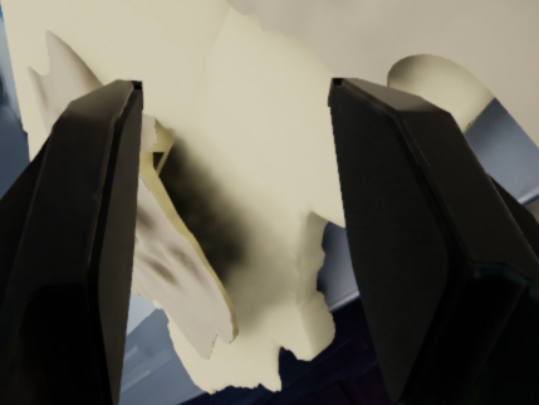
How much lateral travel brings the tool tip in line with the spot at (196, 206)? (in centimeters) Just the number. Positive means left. 1.2
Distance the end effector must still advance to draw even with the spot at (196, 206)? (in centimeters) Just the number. 12.3
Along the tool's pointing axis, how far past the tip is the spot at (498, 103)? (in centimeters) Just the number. 6.4
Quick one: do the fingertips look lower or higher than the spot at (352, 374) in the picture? higher
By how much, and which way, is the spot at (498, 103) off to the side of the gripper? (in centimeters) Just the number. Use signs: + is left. -8.4
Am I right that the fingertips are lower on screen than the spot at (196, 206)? no
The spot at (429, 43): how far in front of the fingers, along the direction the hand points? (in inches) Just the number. 1.9
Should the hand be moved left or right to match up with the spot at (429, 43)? right
